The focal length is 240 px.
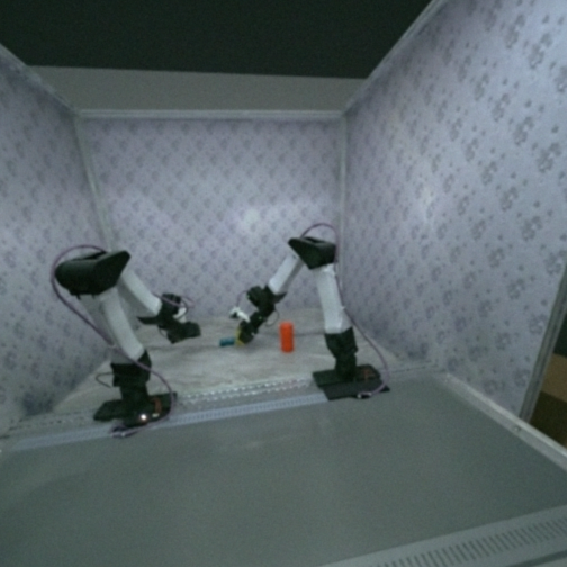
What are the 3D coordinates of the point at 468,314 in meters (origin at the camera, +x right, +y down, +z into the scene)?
(0.509, 0.097, 0.682)

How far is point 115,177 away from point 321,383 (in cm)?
132.0

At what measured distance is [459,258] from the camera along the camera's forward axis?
71.3 cm

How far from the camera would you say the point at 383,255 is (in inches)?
42.20

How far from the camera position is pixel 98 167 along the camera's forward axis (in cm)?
117.9

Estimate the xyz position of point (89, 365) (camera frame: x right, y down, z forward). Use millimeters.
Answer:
(-781, 337, 895)

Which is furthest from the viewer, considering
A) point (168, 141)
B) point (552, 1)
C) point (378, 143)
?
point (168, 141)

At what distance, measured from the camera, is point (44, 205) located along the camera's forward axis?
0.830m

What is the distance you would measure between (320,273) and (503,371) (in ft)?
1.669

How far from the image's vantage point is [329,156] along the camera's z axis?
1390mm

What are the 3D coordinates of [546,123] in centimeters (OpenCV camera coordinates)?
(50.3, -29.8, 53.2)

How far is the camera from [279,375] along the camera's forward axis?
755 millimetres

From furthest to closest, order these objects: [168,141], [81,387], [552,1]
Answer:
[168,141]
[81,387]
[552,1]

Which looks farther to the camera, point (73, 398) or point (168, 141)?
point (168, 141)

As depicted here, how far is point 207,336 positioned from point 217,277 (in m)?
0.390

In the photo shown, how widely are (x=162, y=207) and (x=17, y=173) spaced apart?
547mm

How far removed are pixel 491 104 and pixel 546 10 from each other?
0.134 meters

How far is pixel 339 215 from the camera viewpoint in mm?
1396

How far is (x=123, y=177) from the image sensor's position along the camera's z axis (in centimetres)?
120.4

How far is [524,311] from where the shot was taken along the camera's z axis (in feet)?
1.808

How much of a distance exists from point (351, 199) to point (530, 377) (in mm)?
1025

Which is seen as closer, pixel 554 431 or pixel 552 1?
pixel 552 1

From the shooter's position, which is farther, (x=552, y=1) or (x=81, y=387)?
(x=81, y=387)
